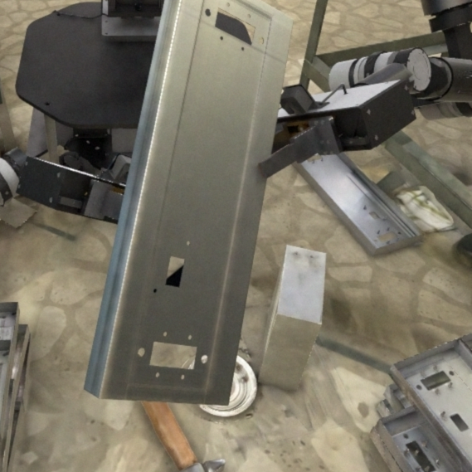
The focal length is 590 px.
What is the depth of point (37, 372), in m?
1.069
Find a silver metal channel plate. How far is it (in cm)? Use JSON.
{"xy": [206, 205], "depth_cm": 51.9}
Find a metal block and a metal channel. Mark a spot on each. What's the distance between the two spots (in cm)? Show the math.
Metal block: at (294, 324), depth ≈ 93.1 cm
Metal channel: at (347, 186), depth ≈ 147.4 cm
Offset in the image plane ≈ 33.5 cm
Depth offset = 147.4 - 93.1 = 54.3 cm
Distance = √(offset in the image plane² + depth offset²) = √(33.5² + 54.3²) = 63.8 cm
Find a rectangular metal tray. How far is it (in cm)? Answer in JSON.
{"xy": [460, 398], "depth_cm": 92.9}
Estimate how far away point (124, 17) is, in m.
1.386
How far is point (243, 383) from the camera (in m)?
1.063
